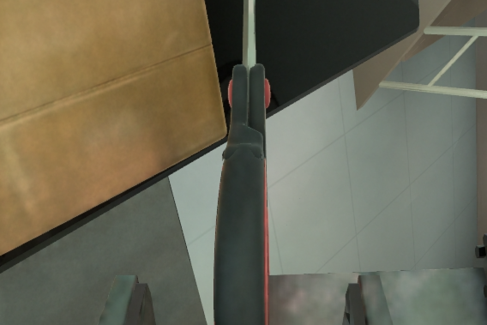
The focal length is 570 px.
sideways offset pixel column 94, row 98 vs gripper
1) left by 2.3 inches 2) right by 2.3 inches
1)
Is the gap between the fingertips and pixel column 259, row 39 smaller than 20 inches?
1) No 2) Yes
2)
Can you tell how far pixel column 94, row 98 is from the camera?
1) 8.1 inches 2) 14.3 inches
1)
